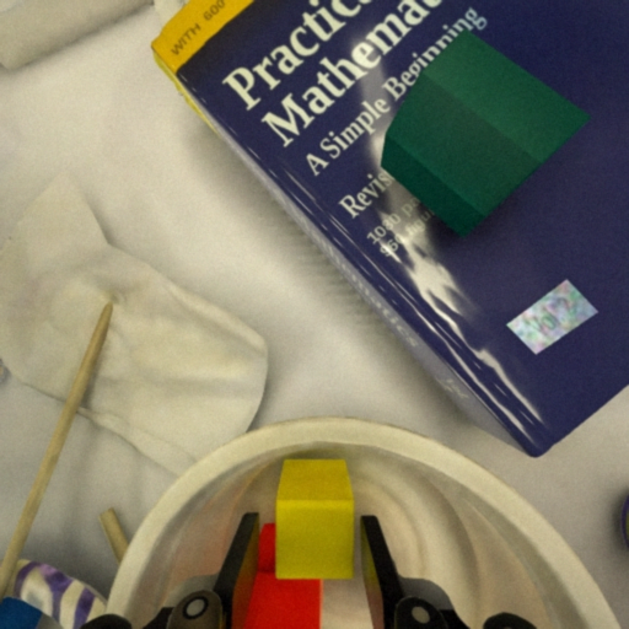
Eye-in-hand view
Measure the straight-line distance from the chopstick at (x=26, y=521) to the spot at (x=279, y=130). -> roughly 208 mm
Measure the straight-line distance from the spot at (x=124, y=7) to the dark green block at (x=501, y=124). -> roughly 274 mm
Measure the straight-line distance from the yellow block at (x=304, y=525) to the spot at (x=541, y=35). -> roughly 210 mm
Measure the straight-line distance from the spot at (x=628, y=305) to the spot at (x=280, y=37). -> roughly 174 mm
